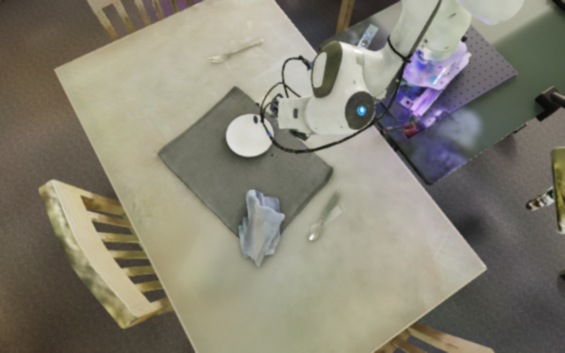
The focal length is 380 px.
Input: What distance separates the wooden chair at (125,295) from the camera (cm)? A rough figure will do.
Output: About 88 cm.
Input: Need depth of the blue cloth at (267,235) from the camera. (in cm) A rough figure will do.
Output: The camera is 100 cm from the blue cloth at (267,235).
Input: What's the spatial distance between the blue cloth at (267,235) and the spot at (518,322) (cm)? A rough figure will do.
Output: ~137 cm
Input: Is the camera more than 53 cm away from the dark placemat at (207,141)? True or false?
Output: True.
